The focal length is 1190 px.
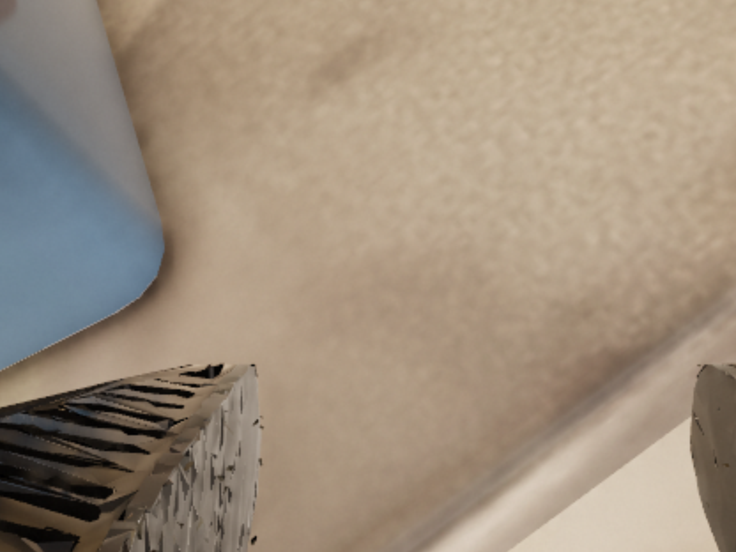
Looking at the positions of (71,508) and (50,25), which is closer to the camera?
(71,508)

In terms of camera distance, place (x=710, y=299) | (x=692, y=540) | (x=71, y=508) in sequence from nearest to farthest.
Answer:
(x=71, y=508) < (x=710, y=299) < (x=692, y=540)

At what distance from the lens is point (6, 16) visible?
5.36 inches

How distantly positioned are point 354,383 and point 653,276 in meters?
0.037

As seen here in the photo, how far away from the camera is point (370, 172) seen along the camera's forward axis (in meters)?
0.155

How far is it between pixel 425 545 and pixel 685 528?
0.126 m

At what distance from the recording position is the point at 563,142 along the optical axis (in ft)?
0.485

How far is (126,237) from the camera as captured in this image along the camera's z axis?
0.148 m

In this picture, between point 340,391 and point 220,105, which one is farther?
point 220,105

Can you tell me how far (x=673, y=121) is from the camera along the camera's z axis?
0.473 feet

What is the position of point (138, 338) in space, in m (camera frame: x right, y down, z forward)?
(-0.030, 0.008, 0.156)

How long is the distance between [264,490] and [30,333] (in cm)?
3.7

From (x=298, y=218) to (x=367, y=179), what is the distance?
0.010 m

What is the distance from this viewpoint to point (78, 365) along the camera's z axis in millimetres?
157

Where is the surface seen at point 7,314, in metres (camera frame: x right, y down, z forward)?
(-0.044, 0.005, 0.148)

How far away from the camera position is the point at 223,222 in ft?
0.524

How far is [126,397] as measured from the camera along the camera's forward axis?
8.6 cm

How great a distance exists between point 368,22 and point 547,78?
0.029m

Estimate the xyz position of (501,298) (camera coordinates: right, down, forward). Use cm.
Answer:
(1.6, 0.3, 14.2)

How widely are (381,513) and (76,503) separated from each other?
74 millimetres

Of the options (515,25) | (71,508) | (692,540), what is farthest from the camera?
(692,540)

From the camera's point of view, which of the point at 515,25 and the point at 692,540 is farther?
the point at 692,540

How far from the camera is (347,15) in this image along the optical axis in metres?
0.168
